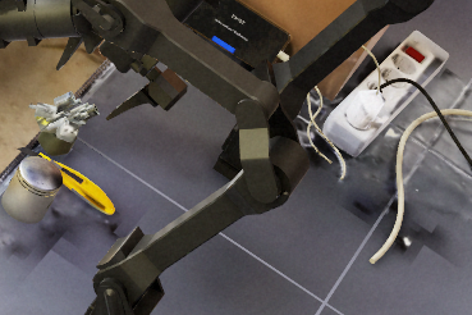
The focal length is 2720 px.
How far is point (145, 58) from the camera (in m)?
3.368
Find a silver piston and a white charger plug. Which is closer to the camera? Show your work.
Silver piston: at (40, 195), depth ≈ 336.5 cm
White charger plug: at (366, 100), depth ≈ 373.2 cm
Comparison: 336.5 < 373.2
Answer: silver piston
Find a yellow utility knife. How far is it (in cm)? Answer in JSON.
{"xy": [104, 204], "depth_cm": 345.9}
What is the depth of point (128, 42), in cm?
301.1
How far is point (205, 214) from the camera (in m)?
3.090
